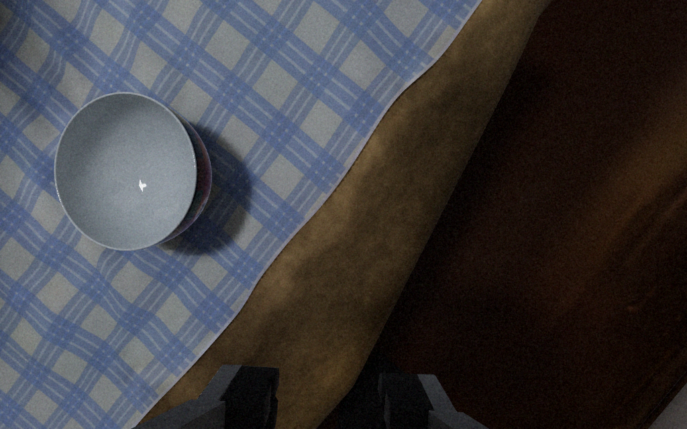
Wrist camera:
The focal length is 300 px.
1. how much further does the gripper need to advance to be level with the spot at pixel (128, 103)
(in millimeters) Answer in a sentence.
The forward distance from the fingertips along the tool axis to the spot at pixel (128, 103) is 151 millimeters.
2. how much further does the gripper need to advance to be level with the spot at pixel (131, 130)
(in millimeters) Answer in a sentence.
The forward distance from the fingertips along the tool axis to the spot at pixel (131, 130) is 171 millimeters.
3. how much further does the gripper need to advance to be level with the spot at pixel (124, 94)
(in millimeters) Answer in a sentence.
The forward distance from the fingertips along the tool axis to the spot at pixel (124, 94) is 137 millimeters.
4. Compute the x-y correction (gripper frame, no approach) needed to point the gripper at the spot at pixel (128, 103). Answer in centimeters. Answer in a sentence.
In gripper coordinates, pointing the fingers straight at the spot at pixel (128, 103) calls for a shift of 15.7 centimeters left and 13.0 centimeters up.
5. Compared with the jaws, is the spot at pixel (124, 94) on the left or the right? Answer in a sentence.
To center on the spot at pixel (124, 94), the arm must translate left.
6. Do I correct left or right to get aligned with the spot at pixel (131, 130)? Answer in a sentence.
Relative to the end effector, the spot at pixel (131, 130) falls on the left.
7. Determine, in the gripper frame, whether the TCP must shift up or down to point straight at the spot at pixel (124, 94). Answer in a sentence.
In the end effector's frame, the vertical direction toward the spot at pixel (124, 94) is up.
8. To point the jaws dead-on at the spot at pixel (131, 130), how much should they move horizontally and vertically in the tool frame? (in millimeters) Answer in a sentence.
To center the spot at pixel (131, 130) on the tool axis, the gripper moves 169 millimeters left and 115 millimeters up.
